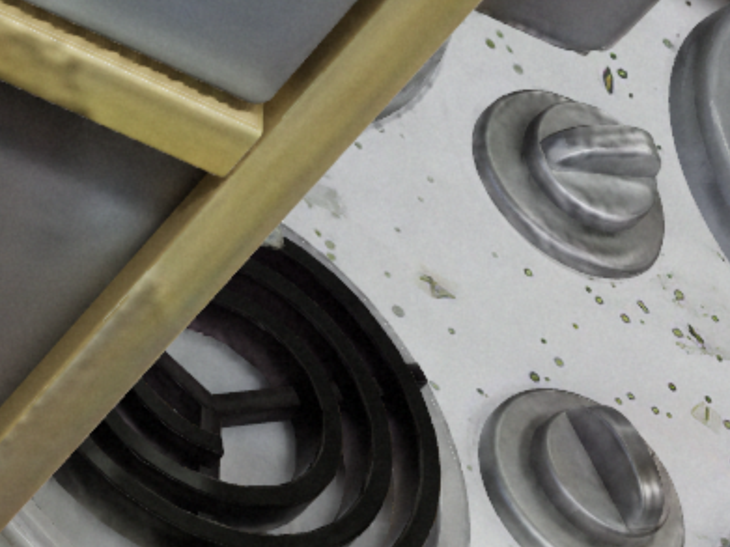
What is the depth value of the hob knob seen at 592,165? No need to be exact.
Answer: Approximately 0.94 metres.
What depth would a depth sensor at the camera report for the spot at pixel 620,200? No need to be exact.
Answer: Approximately 0.95 metres.
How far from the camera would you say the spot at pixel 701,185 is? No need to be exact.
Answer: Approximately 0.98 metres.
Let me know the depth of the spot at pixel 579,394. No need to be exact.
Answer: Approximately 0.91 metres.
